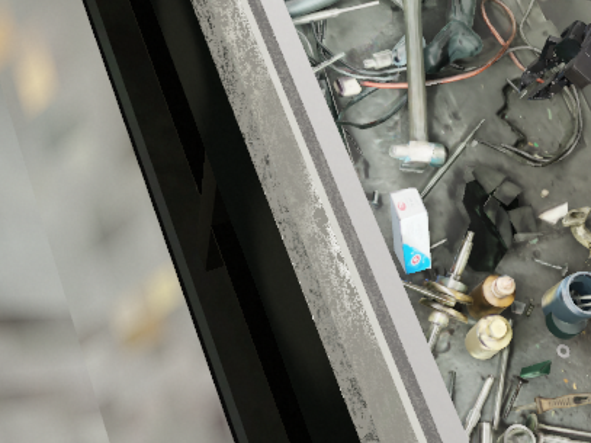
How far off is the crankshaft at <445, 298> from whoever took this picture? Measure in feet. Roughly is fine. The estimated depth of the crankshaft at <445, 298> from the camera is 5 feet.
How far away from the viewer does the black angular sheet at <491, 209> sit? Measure in feet. Roughly is fine. From the viewpoint of this photo, the black angular sheet at <491, 209> is 6 feet away.
For this image, determine the depth of the surface at <510, 42>. Measure in feet. Roughly is fine. Relative to the camera, the surface at <510, 42> sits at a depth of 6 feet.
Give me the depth of the surface at <416, 240>. Measure in feet. Roughly is fine. As far as I can tell, the surface at <416, 240> is 5 feet from the camera.
